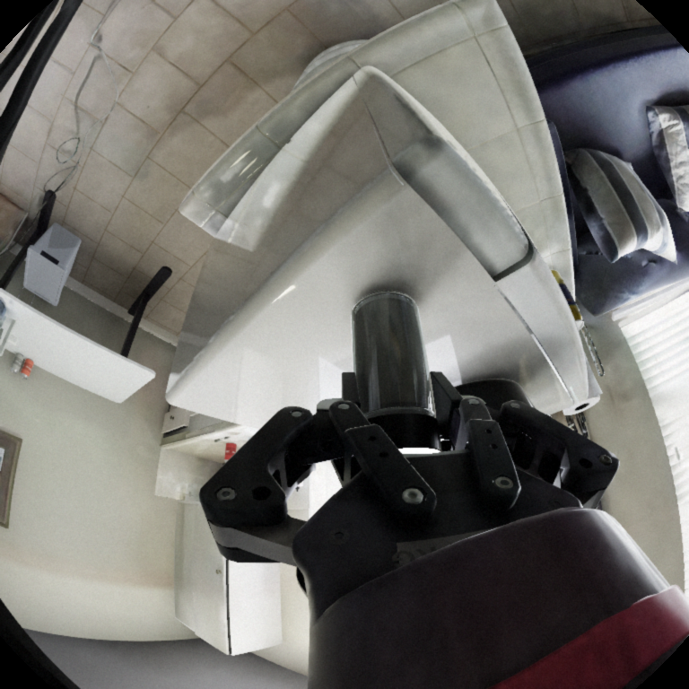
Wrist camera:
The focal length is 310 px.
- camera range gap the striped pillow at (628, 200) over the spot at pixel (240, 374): 0.331 metres.
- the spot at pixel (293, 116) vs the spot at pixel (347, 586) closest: The spot at pixel (347, 586).
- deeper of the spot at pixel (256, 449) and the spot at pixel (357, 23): The spot at pixel (357, 23).
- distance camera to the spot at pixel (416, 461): 0.091 metres.
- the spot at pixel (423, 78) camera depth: 0.284 metres.
